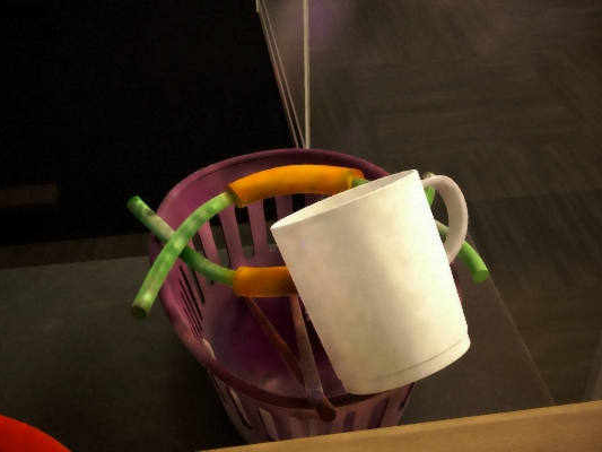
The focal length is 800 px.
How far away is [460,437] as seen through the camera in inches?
9.59

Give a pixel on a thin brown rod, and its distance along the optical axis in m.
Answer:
[289, 361], 0.400 m

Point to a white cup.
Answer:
[391,311]

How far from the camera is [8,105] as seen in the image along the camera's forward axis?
2.060 m

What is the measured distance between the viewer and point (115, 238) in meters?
1.588

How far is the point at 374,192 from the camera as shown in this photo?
33.3cm

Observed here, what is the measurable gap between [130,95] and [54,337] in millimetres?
1645

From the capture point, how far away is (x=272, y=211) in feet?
5.427

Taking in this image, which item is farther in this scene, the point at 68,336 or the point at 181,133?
the point at 181,133

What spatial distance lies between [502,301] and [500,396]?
9.0cm

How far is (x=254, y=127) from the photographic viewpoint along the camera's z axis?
194.7cm

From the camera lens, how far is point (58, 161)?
1834mm

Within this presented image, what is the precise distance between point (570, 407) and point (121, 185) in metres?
1.573

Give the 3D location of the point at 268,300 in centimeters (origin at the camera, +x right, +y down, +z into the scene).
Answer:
(-2.2, 5.1, 54.9)

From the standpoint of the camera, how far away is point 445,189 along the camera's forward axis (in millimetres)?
392

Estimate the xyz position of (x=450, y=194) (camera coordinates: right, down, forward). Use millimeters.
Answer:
(74, -15, 392)

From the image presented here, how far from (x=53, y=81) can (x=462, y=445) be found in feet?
6.906

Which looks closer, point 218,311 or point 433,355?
point 433,355

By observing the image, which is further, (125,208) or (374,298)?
(125,208)
